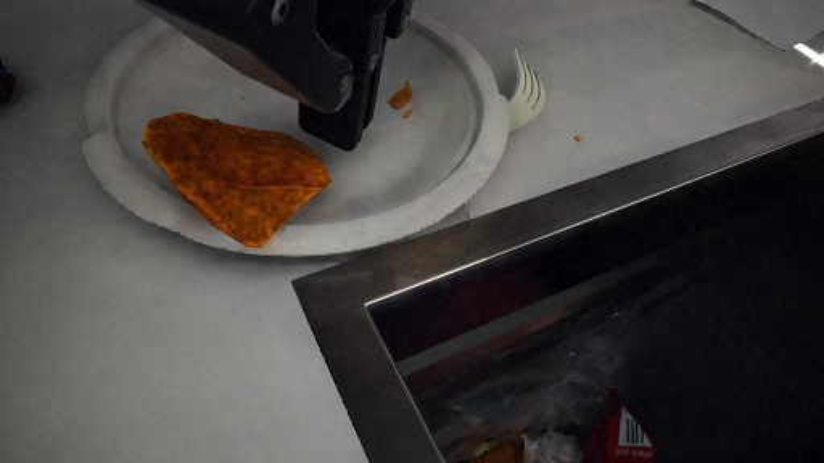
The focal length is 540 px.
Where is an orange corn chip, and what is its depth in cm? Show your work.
Position in the image: (261, 185)
Edge pixels: (186, 112), (290, 216)
Size in pixels = √((290 - 186)² + (216 - 112)²) = 147 px
True size ≈ 4.2 cm
Distance = focal length · true size / size in pixels = 540 · 4.2 / 147 = 15.4 cm
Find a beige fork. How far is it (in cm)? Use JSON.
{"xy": [528, 89], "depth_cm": 22.0}
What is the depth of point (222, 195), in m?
0.15
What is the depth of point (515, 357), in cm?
37.4
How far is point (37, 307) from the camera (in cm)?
14.8
